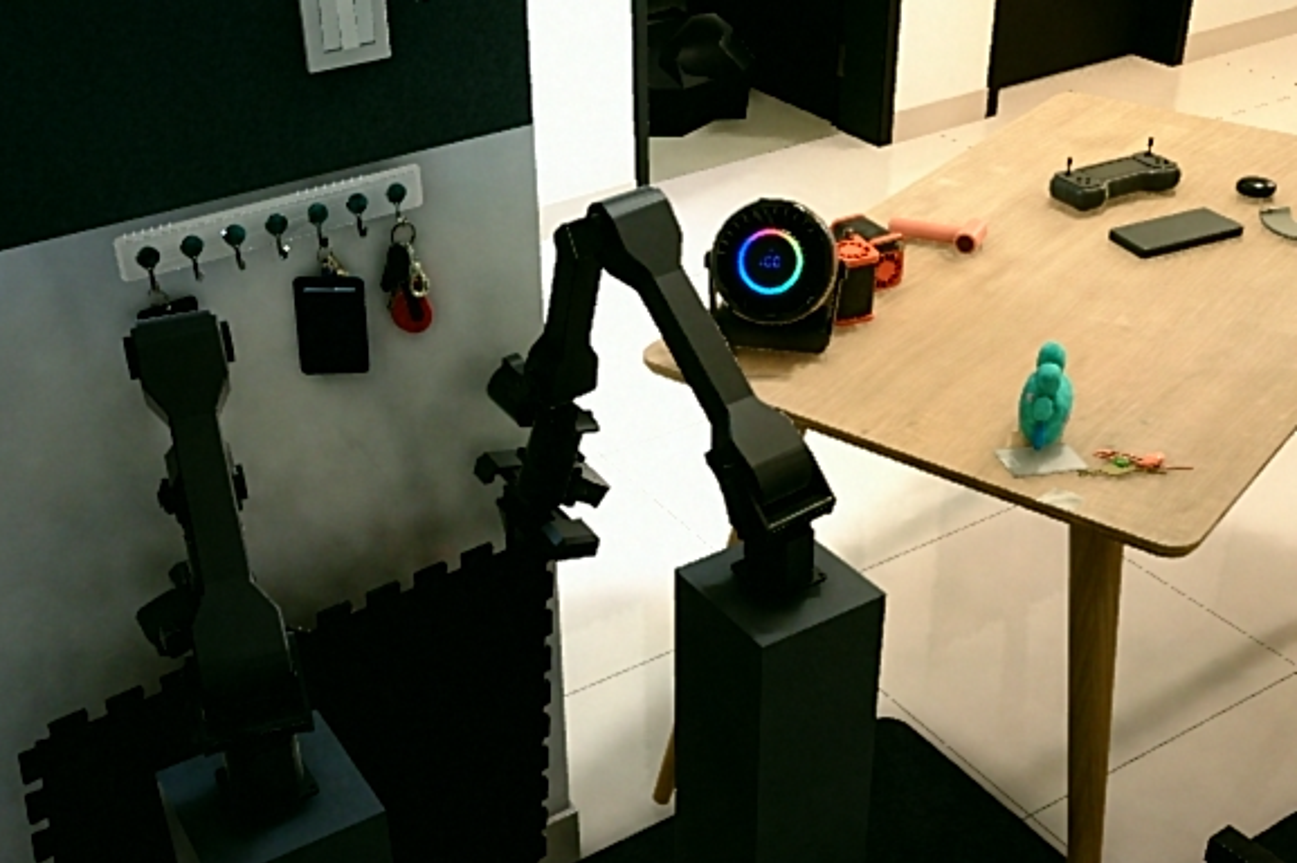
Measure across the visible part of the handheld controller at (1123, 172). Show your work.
True size ~ 19.1 cm
Opposite edges: (1050, 191), (1170, 161)
Size in pixels = sqrt((1170 - 1050)**2 + (191 - 161)**2) = 124 px
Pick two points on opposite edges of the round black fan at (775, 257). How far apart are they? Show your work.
True size ~ 18.9 cm
Opposite edges: (767, 350), (781, 197)
Size in pixels = sqrt((781 - 767)**2 + (350 - 197)**2) = 154 px
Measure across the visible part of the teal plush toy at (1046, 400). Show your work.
True size ~ 10.7 cm
Opposite edges: (1033, 442), (1064, 348)
Size in pixels = sqrt((1064 - 1033)**2 + (442 - 348)**2) = 99 px
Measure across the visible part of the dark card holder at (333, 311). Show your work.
True size ~ 7.2 cm
Opposite edges: (296, 314), (366, 308)
Size in pixels = sqrt((366 - 296)**2 + (314 - 308)**2) = 70 px
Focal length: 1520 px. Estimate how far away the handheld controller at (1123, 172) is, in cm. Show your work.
Depth = focal length * true size / size in pixels = 1520 * 19.1 / 124 = 234.1 cm
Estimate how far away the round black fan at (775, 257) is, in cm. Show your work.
Depth = focal length * true size / size in pixels = 1520 * 18.9 / 154 = 186.5 cm
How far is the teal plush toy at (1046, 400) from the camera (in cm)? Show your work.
Depth = focal length * true size / size in pixels = 1520 * 10.7 / 99 = 164.3 cm
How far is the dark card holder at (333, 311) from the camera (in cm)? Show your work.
Depth = focal length * true size / size in pixels = 1520 * 7.2 / 70 = 156.3 cm
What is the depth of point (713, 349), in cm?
137.3
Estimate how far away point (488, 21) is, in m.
1.551
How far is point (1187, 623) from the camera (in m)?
2.607
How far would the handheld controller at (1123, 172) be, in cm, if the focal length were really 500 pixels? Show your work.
Depth = focal length * true size / size in pixels = 500 * 19.1 / 124 = 77.0 cm
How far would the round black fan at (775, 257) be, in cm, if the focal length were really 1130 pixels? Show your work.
Depth = focal length * true size / size in pixels = 1130 * 18.9 / 154 = 138.7 cm
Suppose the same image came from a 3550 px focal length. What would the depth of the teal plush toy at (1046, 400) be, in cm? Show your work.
Depth = focal length * true size / size in pixels = 3550 * 10.7 / 99 = 383.7 cm
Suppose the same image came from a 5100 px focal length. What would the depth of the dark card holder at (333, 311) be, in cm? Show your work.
Depth = focal length * true size / size in pixels = 5100 * 7.2 / 70 = 524.6 cm
